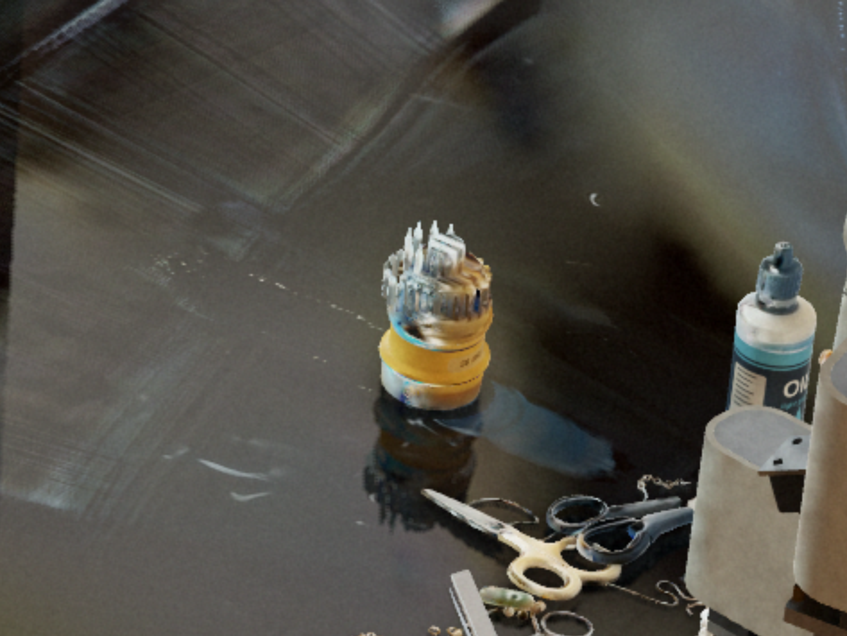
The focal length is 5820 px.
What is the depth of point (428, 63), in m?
3.200
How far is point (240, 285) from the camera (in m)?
3.009
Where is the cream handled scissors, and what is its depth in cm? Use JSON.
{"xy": [545, 558], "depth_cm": 280.7}
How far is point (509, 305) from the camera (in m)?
3.005
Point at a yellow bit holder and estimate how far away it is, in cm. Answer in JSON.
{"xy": [430, 301], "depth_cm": 288.6}
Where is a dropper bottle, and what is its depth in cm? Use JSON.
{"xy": [785, 357], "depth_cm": 285.3}
